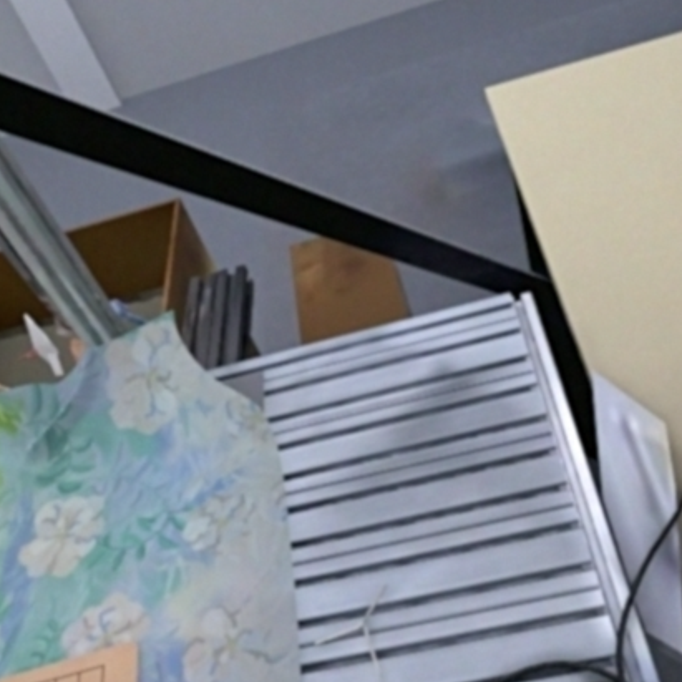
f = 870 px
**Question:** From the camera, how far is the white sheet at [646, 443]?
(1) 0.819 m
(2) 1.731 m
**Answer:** (1)

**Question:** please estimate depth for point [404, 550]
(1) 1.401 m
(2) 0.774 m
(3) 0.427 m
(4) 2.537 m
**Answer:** (2)

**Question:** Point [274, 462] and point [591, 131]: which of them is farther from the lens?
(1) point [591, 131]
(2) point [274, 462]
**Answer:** (1)

